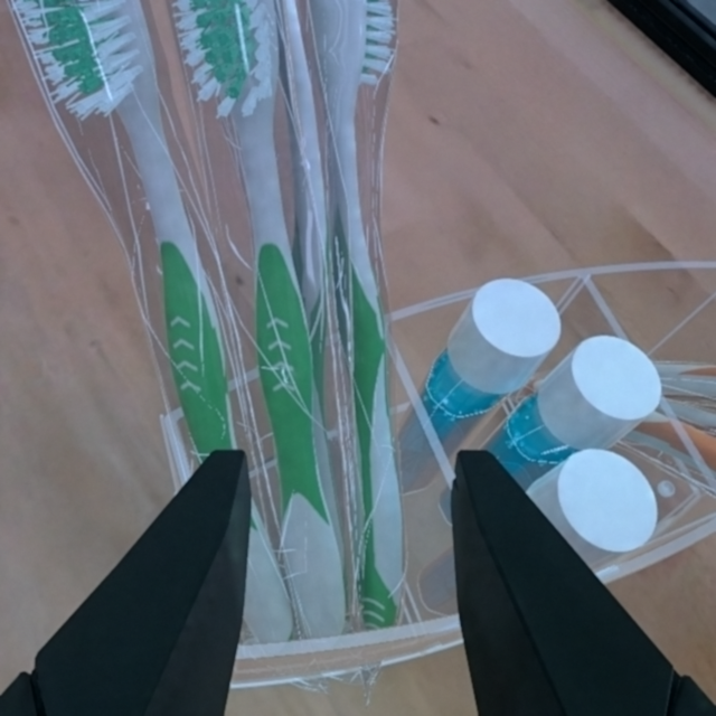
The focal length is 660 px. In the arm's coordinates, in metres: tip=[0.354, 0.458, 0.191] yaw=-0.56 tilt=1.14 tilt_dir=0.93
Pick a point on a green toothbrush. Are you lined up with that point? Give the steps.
Green toothbrush: pixel (256, 76)
Spot straight below the gripper: (293, 606)
Error right in the image ≈ -0.018 m
Error up in the image ≈ 0.057 m
Image right, in the arm's axes = (cos(yaw), sin(yaw)) = (cos(-0.56), sin(-0.56)) = (0.847, -0.531)
Image up, in the arm's axes = (-sin(yaw), cos(yaw)) = (0.531, 0.847)
Move = error right * image right + error up * image up = -0.018 * (0.847, -0.531) + 0.057 * (0.531, 0.847) = (0.015, 0.058) m
Goal = tip + move = (0.354, 0.458) + (0.015, 0.058) = (0.369, 0.516) m
Length of the move = sqrt(0.015^2 + 0.058^2) = 0.060 m
Lined up (within 0.02 m)? 0.060 >= 0.02, so no
